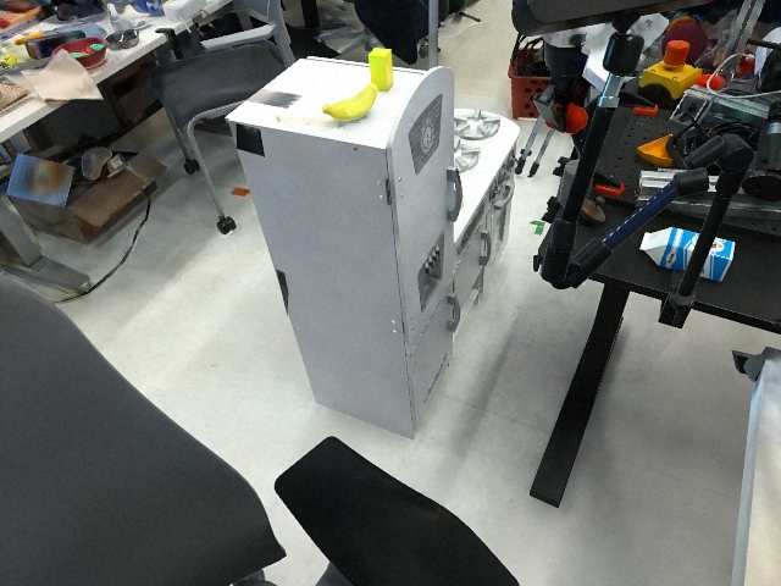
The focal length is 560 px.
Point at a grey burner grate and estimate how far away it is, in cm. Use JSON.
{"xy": [466, 131], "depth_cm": 153.5}
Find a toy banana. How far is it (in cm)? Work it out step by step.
Location: (342, 108)
Edge pixels: (330, 116), (376, 94)
Size in the image = √((376 - 330)² + (116 - 94)²) = 51 px
True size ≈ 8.2 cm
Depth = focal length × true size / size in the image = 560 × 8.2 / 51 = 90.0 cm
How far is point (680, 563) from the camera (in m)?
1.15
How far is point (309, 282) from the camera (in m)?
1.12
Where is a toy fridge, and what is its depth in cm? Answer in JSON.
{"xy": [413, 161], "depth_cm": 88.6}
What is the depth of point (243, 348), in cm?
164.9
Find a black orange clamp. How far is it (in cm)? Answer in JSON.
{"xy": [601, 181], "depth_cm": 85.1}
